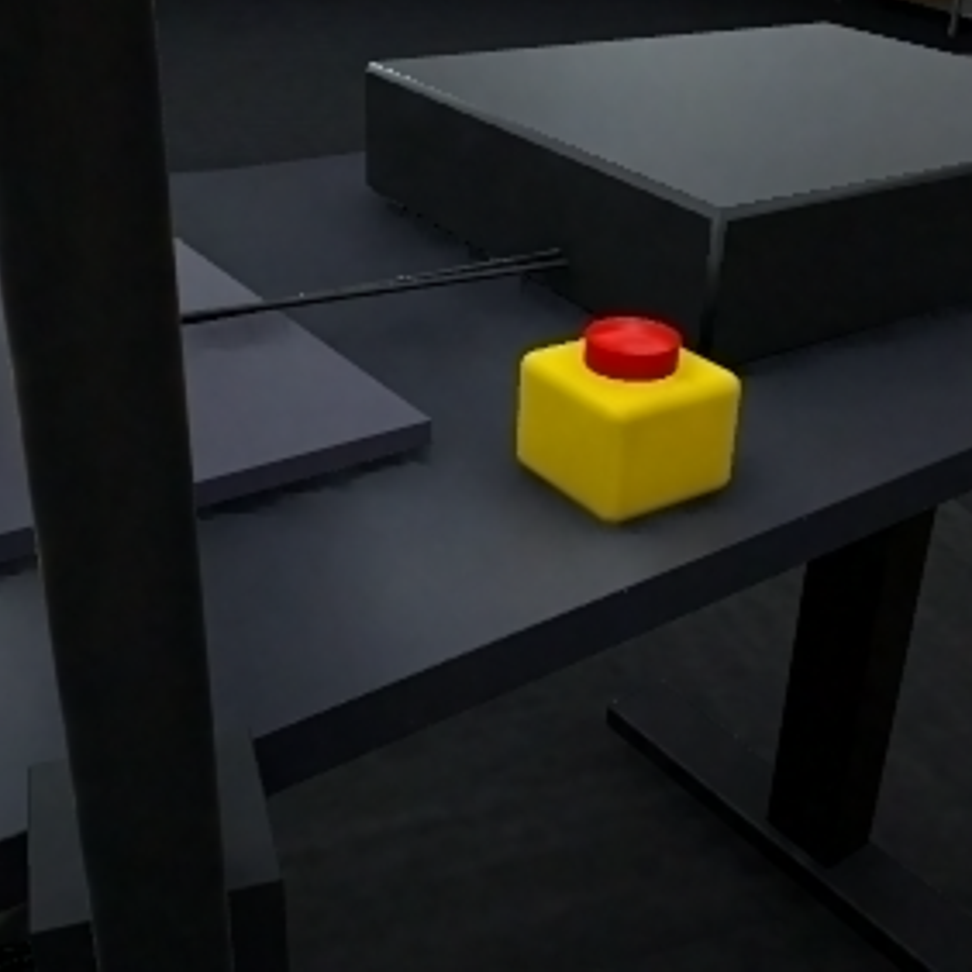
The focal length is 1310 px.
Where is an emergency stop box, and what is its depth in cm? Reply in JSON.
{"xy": [622, 415], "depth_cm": 51.2}
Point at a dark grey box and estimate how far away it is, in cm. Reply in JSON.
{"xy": [625, 146], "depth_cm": 73.0}
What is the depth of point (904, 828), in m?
1.424
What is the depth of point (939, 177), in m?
0.723
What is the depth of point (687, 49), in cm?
98.4
